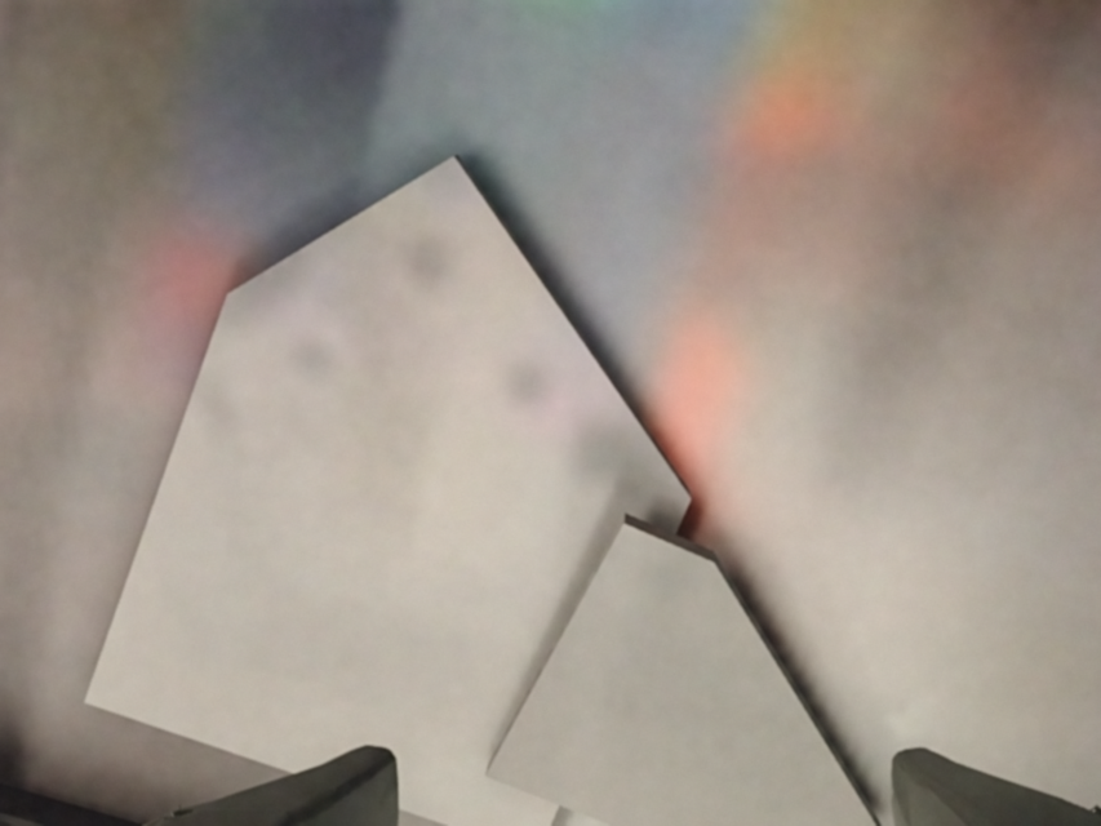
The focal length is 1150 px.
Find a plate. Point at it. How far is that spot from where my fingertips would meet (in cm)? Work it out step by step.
Where the fingertips would meet: pixel (641, 773), depth ≈ 12.6 cm
Plate: pixel (686, 688), depth ≈ 16.0 cm
Forward = object depth − fingertip depth = 16.0 − 12.6 = 3.4 cm
Right of the fingertips ≈ 0.6 cm
Down from the fingertips ≈ -0.1 cm
Straight-line distance = √(forward² + right² + down²) = √(3.4² + 0.6² + (-0.1)²) = 3.5 cm
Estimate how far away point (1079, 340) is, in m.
0.15
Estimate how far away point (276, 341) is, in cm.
15.0
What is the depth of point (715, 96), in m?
0.14
